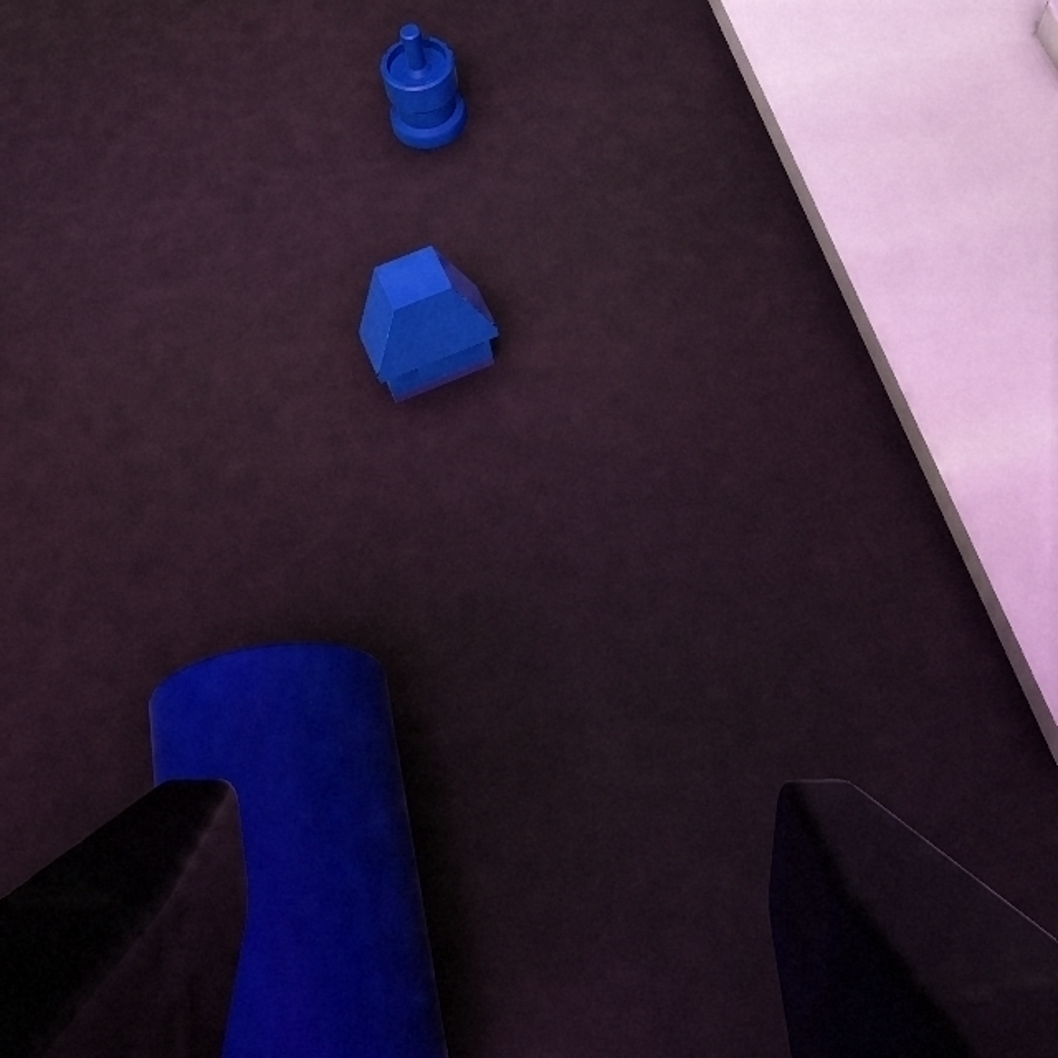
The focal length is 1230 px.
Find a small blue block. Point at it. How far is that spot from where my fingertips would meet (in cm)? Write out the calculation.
Where the fingertips would meet: pixel (507, 851), depth ≈ 7.8 cm
Small blue block: pixel (417, 336), depth ≈ 19.8 cm
Forward = object depth - fingertip depth = 19.8 - 7.8 = 12.0 cm
Right of the fingertips ≈ -1.6 cm
Down from the fingertips ≈ -5.1 cm
Distance = √(forward² + right² + down²) = √(12.0² + (-1.6)² + (-5.1)²) = 13.1 cm
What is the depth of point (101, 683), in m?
0.196
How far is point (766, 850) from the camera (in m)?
0.175
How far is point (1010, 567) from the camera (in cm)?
18.4
